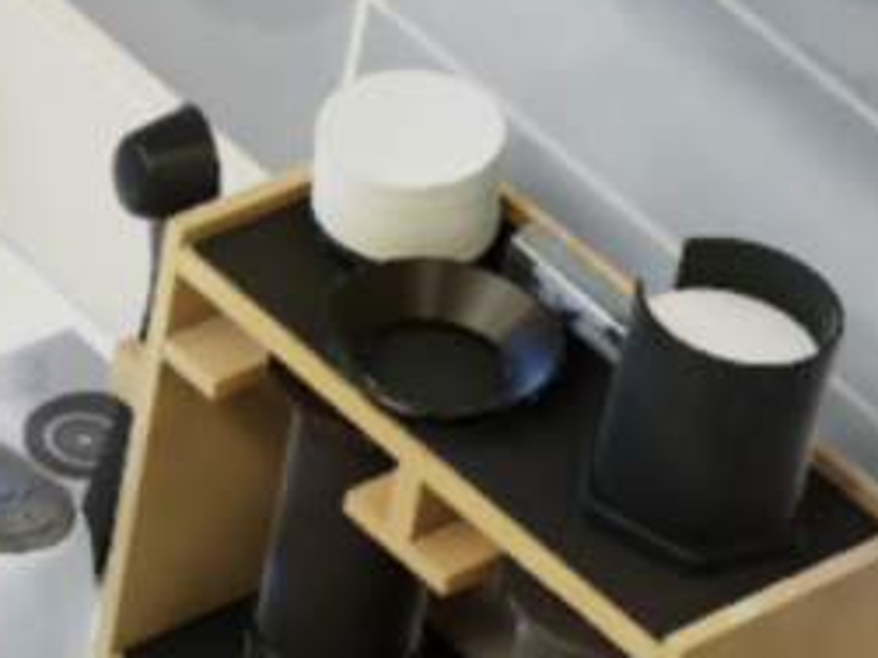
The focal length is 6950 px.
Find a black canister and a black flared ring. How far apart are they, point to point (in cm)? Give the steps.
Black canister: at (662, 460), depth: about 220.6 cm
Black flared ring: at (428, 285), depth: about 229.7 cm
Difference in the image plane: about 9.6 cm
Depth difference = 229.7 - 220.6 = 9.1 cm
Distance = sqrt(difference in the image plane^2 + depth difference^2) = sqrt(9.6^2 + 9.1^2) = 13.2 cm
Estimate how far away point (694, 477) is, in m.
2.205
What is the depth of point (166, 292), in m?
2.324
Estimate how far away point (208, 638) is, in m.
2.431
